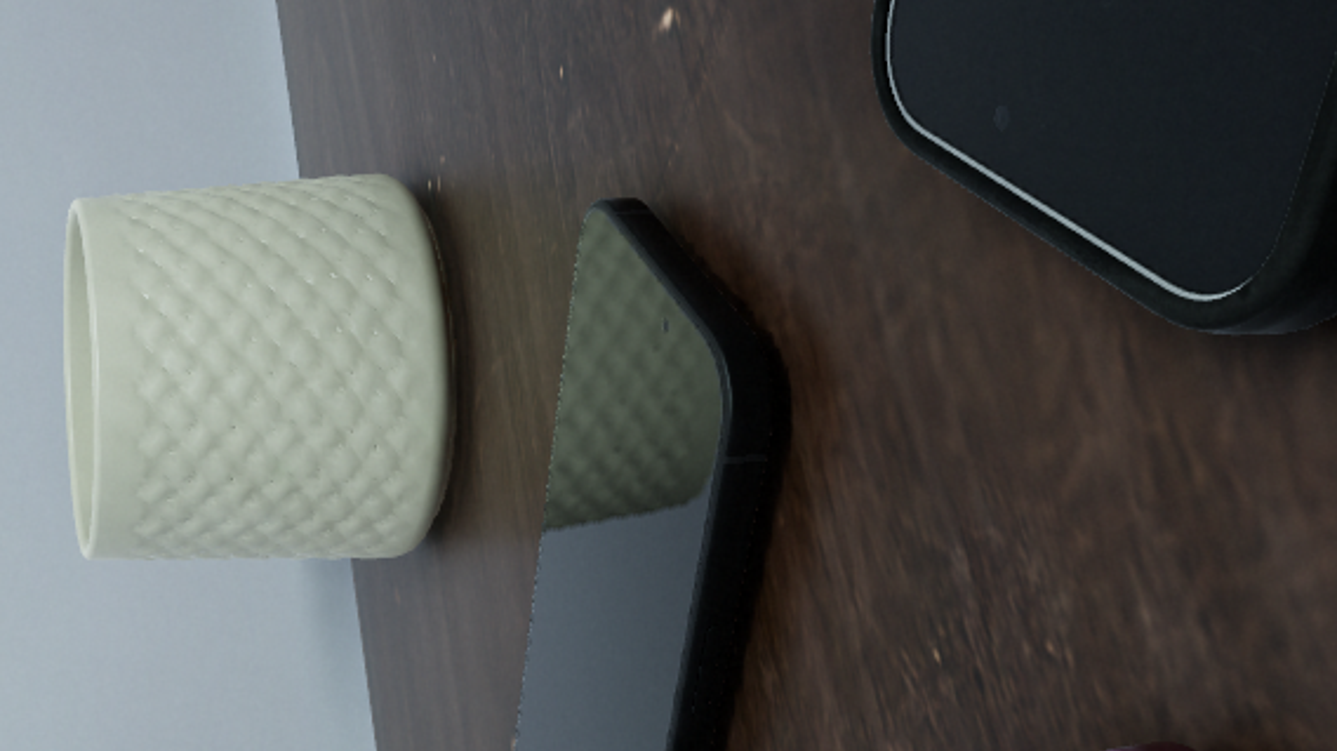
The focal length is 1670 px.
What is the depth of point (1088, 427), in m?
0.189
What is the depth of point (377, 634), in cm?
49.8
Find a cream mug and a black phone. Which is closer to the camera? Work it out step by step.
Cream mug: at (224, 443), depth ~ 38.9 cm
Black phone: at (639, 528), depth ~ 28.1 cm
Compare the depths: 28.1 < 38.9
Answer: black phone
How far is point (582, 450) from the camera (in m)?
0.307
